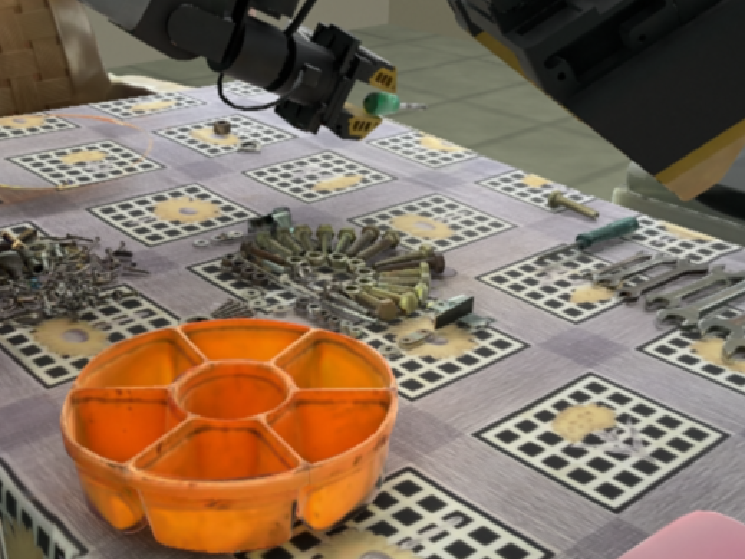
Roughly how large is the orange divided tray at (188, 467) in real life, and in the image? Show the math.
Real span ≈ 18.8 cm
Edges: (61, 435), (390, 435)
Span in pixels = 390 - 61 = 329 px
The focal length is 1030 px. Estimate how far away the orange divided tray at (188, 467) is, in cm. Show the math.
Distance from the camera = focal length · real span / span in pixels = 1030 · 18.8 / 329 = 58.9 cm
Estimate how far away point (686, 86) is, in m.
0.298
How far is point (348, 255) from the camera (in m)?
0.938
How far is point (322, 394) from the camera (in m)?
0.623
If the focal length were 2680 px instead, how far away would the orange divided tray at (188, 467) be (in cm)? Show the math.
Distance from the camera = focal length · real span / span in pixels = 2680 · 18.8 / 329 = 153.1 cm
